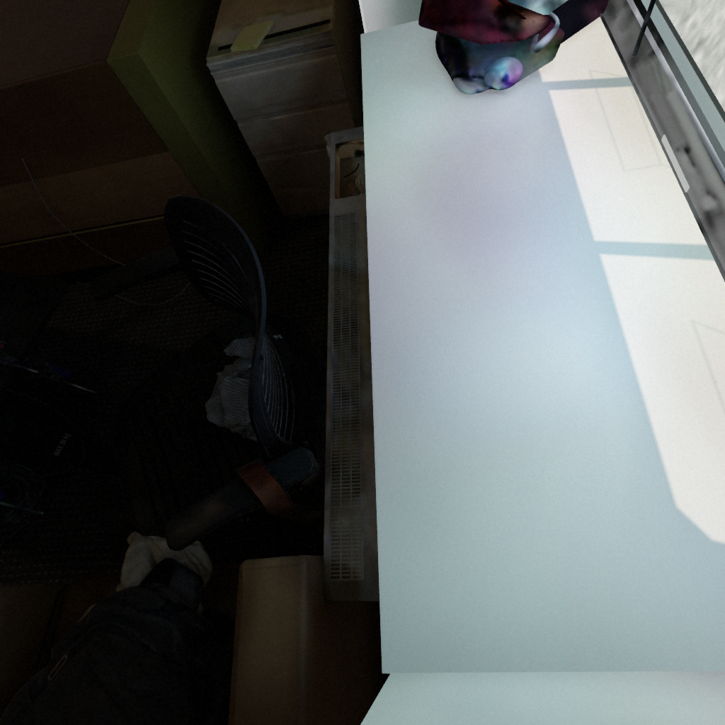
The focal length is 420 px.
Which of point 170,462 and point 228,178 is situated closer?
point 170,462

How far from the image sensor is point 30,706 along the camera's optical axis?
0.71 meters

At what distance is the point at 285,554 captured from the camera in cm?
115.4

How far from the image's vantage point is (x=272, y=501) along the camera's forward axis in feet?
2.07

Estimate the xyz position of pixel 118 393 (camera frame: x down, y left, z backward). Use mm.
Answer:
(117, 923, -1594)

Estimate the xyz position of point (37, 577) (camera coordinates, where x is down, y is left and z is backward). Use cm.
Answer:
(68.5, 103.5, -134.4)

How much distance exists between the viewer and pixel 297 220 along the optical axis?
1.81 metres

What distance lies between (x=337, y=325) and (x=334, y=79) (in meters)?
0.88

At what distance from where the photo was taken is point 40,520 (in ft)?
4.68

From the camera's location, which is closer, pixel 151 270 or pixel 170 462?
pixel 151 270

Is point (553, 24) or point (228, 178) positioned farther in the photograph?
point (228, 178)

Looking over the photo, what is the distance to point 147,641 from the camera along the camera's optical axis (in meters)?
0.69

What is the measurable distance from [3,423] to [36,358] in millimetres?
154

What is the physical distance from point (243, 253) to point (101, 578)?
83.9 cm

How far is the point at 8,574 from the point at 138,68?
158.4 centimetres

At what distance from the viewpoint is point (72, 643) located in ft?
2.41

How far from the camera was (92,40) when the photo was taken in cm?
114.6
